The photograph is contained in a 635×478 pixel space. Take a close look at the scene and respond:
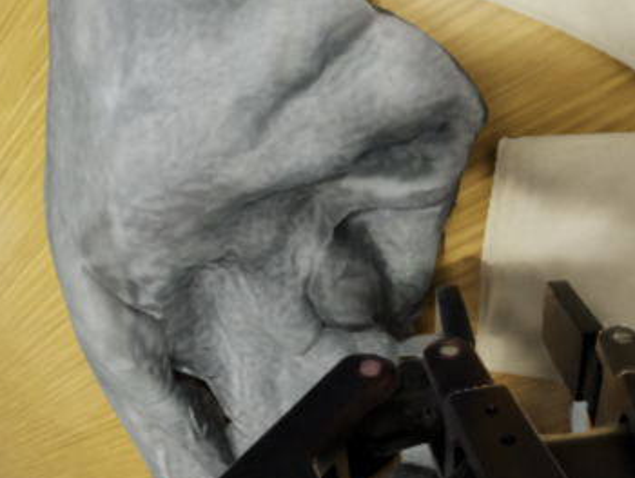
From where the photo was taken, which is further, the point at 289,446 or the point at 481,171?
the point at 481,171

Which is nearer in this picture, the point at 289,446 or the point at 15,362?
the point at 289,446

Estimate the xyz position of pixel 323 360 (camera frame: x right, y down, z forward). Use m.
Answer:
(0.002, 0.041, 0.182)

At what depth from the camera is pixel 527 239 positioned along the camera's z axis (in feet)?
0.596

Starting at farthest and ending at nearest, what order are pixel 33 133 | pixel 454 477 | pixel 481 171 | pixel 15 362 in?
1. pixel 15 362
2. pixel 33 133
3. pixel 481 171
4. pixel 454 477

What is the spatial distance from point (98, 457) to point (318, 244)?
0.296 metres

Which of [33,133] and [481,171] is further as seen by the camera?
[33,133]

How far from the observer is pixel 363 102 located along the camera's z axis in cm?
15.1

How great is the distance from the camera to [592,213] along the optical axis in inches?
6.66

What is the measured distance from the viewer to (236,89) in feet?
0.478

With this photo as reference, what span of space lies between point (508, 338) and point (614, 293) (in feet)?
0.153

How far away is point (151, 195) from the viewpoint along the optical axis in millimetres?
147

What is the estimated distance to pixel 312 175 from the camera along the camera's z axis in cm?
16.2

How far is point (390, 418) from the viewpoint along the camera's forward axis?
11.5cm

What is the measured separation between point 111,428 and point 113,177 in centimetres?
25.0

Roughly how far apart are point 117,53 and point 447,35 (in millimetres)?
102

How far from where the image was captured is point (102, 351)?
0.607 ft

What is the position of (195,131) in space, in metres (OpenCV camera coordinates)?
(-0.034, -0.029, 0.145)

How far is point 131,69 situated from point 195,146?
0.029m

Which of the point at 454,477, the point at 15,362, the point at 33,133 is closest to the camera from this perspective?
the point at 454,477

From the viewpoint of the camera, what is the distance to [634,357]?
0.104 meters

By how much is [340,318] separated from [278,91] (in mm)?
75

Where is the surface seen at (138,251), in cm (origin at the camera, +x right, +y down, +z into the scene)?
(-5.7, 0.4, 16.7)
